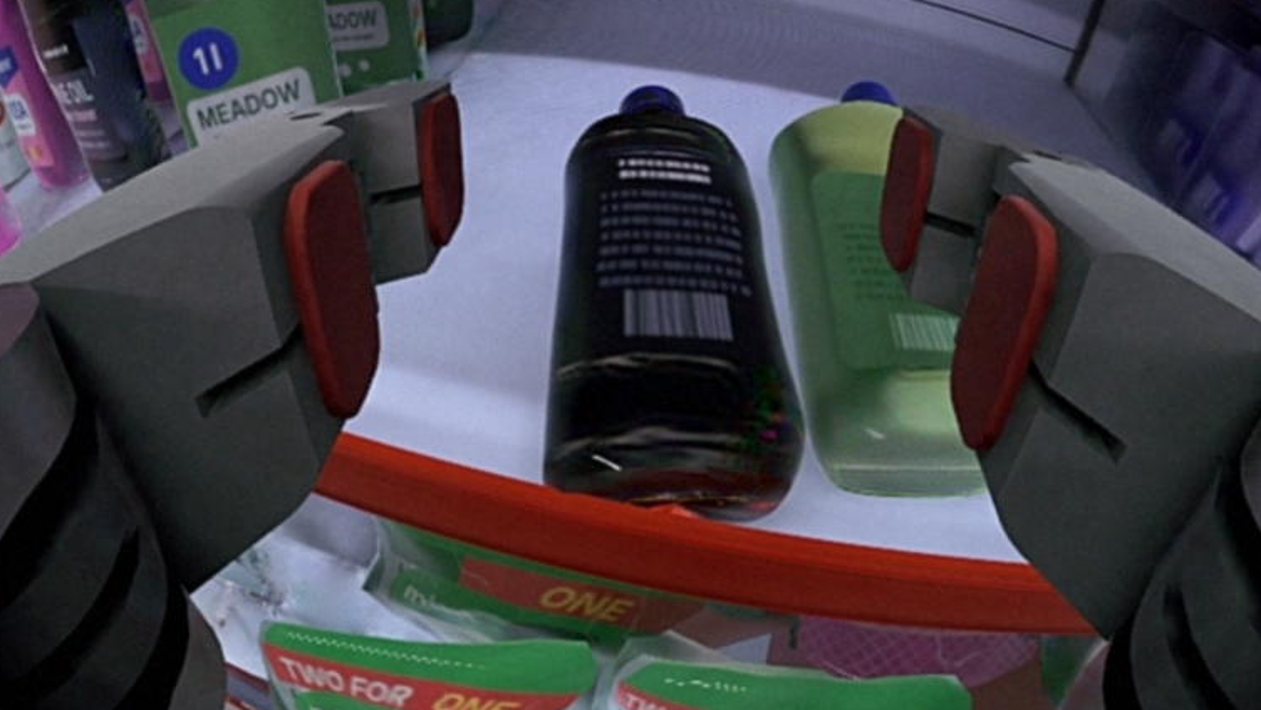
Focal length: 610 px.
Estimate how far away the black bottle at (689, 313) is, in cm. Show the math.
True size ~ 6.5 cm
Edge pixels: (555, 303), (777, 321)
Size in pixels = sqrt((777 - 555)**2 + (321 - 303)**2) = 223 px
Distance = focal length * true size / size in pixels = 610 * 6.5 / 223 = 17.8 cm
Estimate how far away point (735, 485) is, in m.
0.147
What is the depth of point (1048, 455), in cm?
5.5
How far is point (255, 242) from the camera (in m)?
0.050
